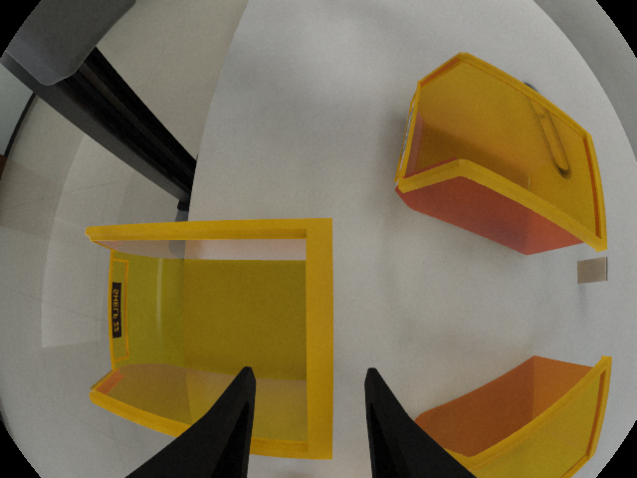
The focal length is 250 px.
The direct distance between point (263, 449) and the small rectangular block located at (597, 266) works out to 47.5cm.
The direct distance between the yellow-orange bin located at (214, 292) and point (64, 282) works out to 172.3cm.
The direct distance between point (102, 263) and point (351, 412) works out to 148.5cm.
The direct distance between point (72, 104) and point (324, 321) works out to 50.4cm.
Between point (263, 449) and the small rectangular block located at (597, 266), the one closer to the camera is point (263, 449).
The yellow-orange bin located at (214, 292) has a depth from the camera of 25.7cm.
